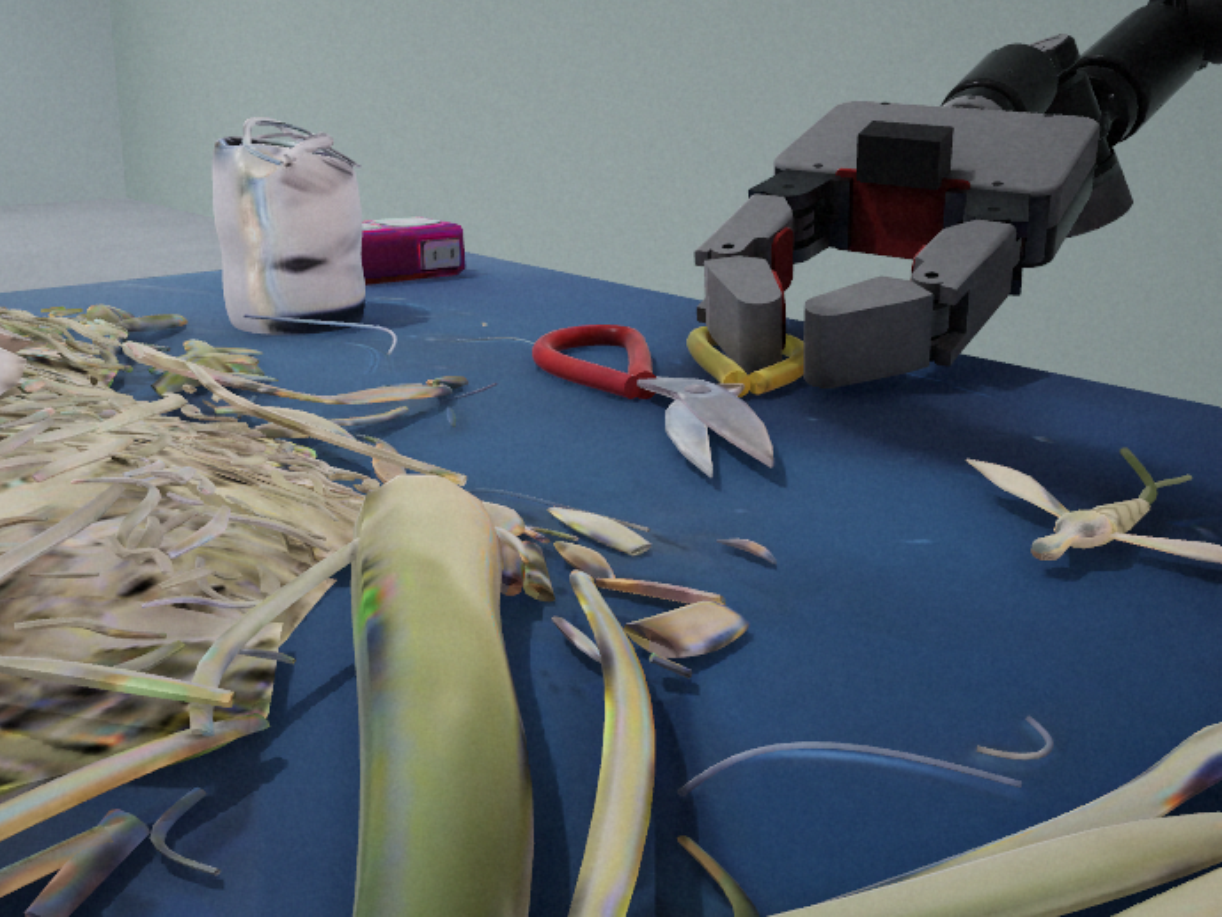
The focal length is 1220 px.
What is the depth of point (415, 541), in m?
0.274
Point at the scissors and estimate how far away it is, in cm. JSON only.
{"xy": [696, 405], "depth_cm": 45.5}
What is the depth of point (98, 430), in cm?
31.5
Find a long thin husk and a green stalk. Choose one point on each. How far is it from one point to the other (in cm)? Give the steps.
Long thin husk: at (618, 875), depth ~ 17.4 cm
Green stalk: at (417, 825), depth ~ 18.2 cm
Difference in the image plane ~ 3.0 cm
Depth difference = 18.2 - 17.4 = 0.8 cm
Total distance = sqrt(difference in the image plane**2 + depth difference**2) = sqrt(3.0**2 + 0.8**2) = 3.1 cm
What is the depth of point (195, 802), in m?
0.221
